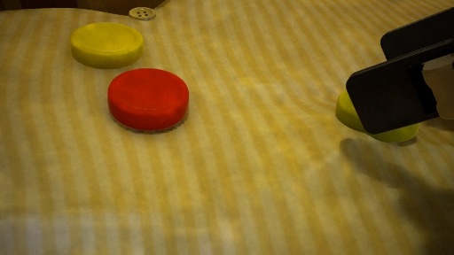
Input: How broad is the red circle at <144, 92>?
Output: 31 millimetres
